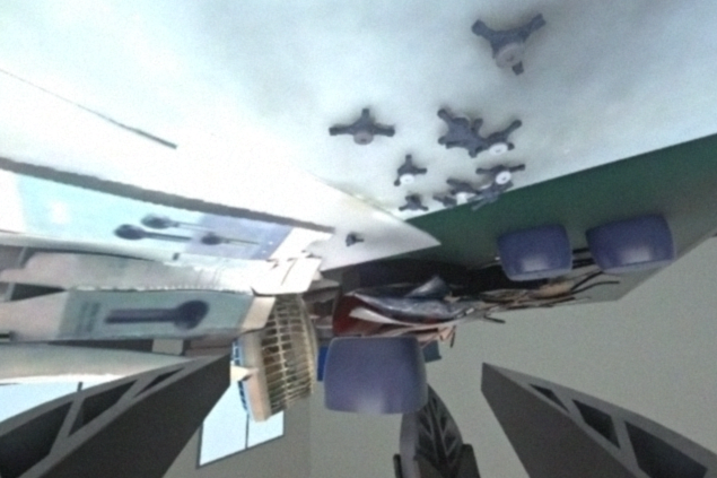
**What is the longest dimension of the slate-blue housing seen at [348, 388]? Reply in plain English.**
9 centimeters.

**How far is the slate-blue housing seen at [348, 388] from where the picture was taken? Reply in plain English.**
The slate-blue housing seen at [348, 388] sits about 25 centimeters away.

